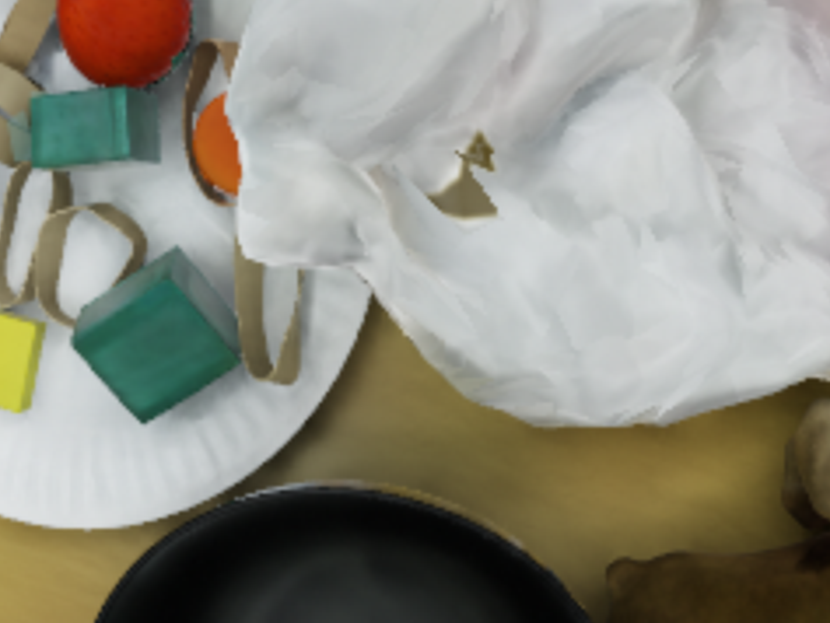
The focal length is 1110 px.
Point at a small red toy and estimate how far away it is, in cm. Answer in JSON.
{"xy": [145, 22], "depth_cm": 32.4}
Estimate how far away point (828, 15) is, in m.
0.344
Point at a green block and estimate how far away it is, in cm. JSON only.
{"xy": [145, 327], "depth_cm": 33.3}
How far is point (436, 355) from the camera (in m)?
0.288
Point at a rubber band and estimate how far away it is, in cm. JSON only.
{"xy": [43, 288], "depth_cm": 36.2}
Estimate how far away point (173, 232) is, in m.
0.369
